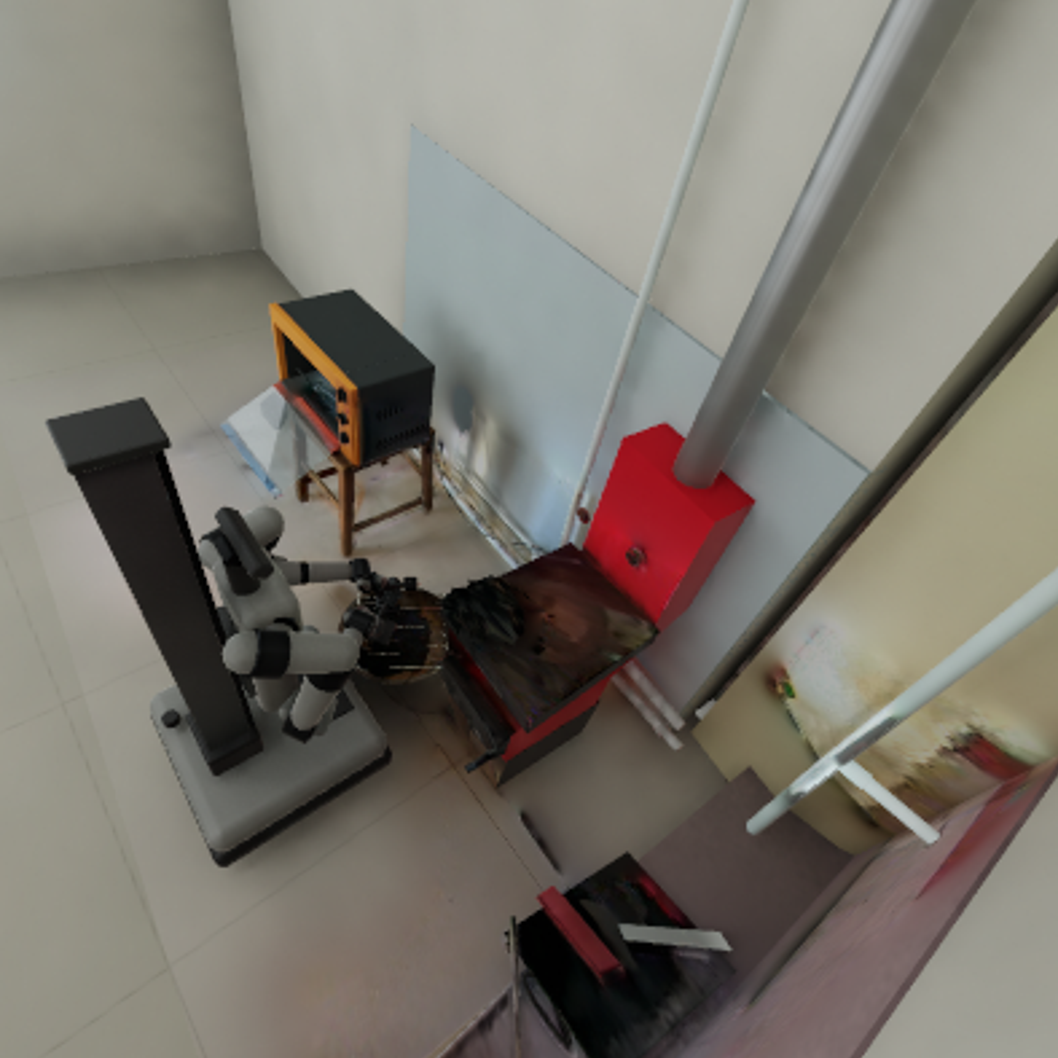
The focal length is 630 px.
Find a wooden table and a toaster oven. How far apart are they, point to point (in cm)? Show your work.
Wooden table: at (345, 465), depth ≈ 199.8 cm
Toaster oven: at (318, 390), depth ≈ 211.4 cm
Difference in the image plane ≈ 29.5 cm
Depth difference = 211.4 - 199.8 = 11.6 cm
Distance = √(difference in the image plane² + depth difference²) = √(29.5² + 11.6²) = 31.7 cm
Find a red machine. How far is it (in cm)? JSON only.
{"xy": [661, 546], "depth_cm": 151.2}
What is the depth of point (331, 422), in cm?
206.6
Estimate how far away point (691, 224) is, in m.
1.329
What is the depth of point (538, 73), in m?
1.525
